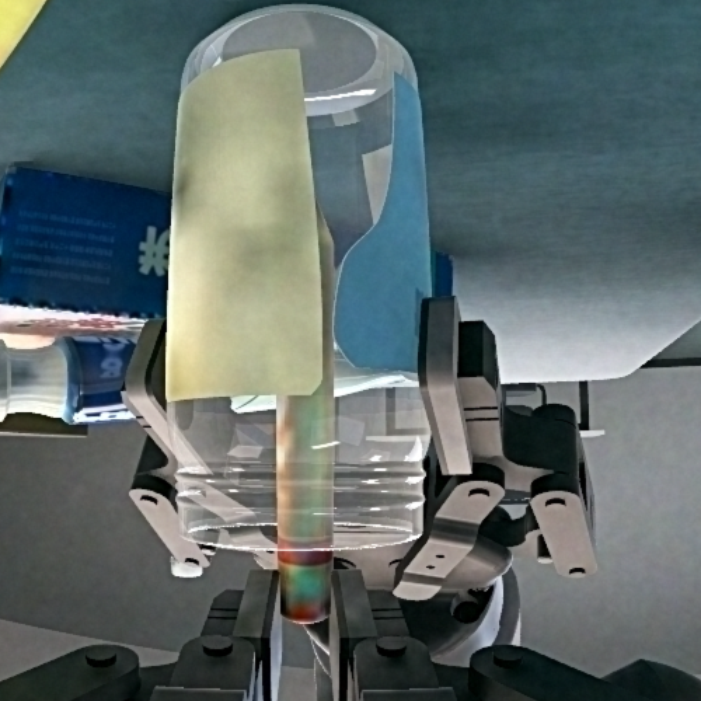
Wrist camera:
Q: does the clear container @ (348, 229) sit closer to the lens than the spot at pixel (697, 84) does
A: Yes
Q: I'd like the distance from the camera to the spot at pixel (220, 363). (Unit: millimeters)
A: 123 mm
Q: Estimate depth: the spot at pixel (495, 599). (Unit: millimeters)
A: 222 mm
